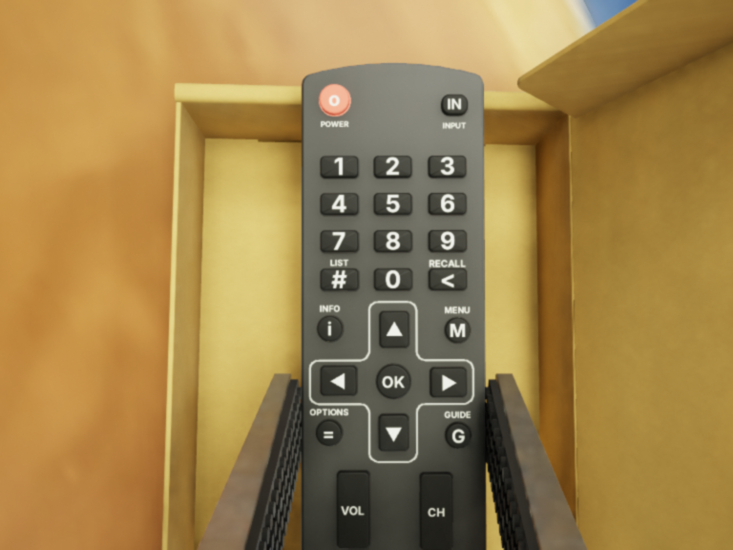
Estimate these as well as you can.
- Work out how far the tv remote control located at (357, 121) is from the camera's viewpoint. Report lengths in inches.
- Roughly 7.9 inches.
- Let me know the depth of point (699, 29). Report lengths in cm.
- About 16.0 centimeters.
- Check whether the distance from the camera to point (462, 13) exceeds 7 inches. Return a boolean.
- True
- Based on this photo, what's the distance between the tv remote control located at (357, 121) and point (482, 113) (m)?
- Around 0.033 meters.
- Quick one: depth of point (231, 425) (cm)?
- It's roughly 25.6 centimeters from the lens.
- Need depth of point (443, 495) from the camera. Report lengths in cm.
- The depth is 19.5 centimeters.
